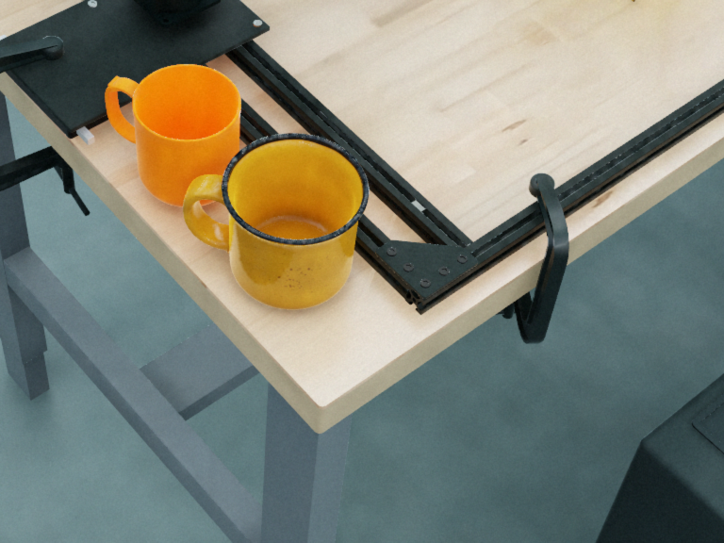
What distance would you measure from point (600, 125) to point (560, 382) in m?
0.889

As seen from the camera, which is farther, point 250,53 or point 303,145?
point 250,53

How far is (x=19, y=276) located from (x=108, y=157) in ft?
1.913

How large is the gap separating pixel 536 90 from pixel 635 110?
91mm

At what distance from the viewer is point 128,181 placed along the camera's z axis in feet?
3.901

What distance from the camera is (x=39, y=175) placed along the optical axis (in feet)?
7.463

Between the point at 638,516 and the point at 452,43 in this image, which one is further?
the point at 638,516

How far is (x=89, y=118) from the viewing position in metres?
1.195

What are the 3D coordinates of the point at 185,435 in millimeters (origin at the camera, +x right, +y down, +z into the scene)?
(-202, 187, 1620)

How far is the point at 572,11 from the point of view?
1.364m

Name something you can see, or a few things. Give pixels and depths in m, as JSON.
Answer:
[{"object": "yellow mug", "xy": [306, 205], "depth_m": 1.157}, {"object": "orange mug", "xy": [205, 131], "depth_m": 1.206}]

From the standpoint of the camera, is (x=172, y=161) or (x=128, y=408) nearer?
(x=172, y=161)

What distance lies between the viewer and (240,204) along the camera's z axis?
1117 mm

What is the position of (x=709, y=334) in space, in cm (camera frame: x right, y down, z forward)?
(53.3, 9.6, 218.4)

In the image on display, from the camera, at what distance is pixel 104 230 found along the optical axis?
87.26 inches

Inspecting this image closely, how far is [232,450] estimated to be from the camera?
1.992m

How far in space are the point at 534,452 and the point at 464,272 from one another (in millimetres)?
950

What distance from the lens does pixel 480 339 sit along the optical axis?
2144mm
